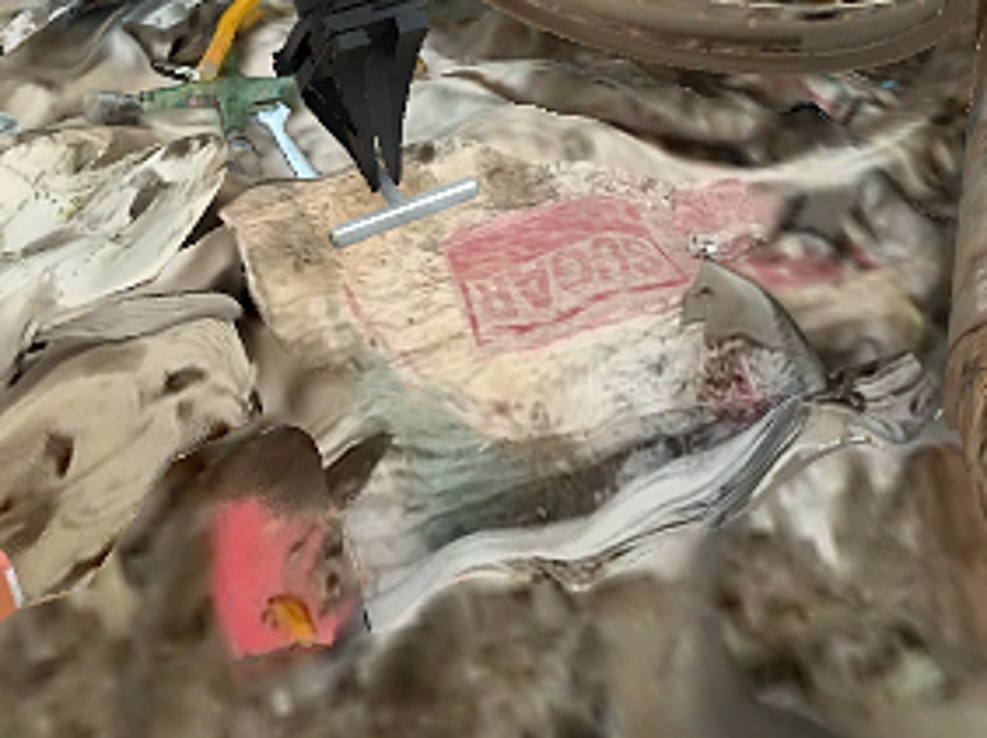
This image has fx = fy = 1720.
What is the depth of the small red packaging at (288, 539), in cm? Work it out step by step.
Physical size: about 6.9 cm
Edge pixels: (224, 552), (342, 529)
Size in the image = sqrt((342 - 224)^2 + (552 - 529)^2) = 120 px
Depth = focal length * physical size / size in the image = 1720 * 6.9 / 120 = 98.9 cm
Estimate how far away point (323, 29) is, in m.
1.000
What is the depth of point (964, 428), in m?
1.016
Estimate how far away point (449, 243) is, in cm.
111.5
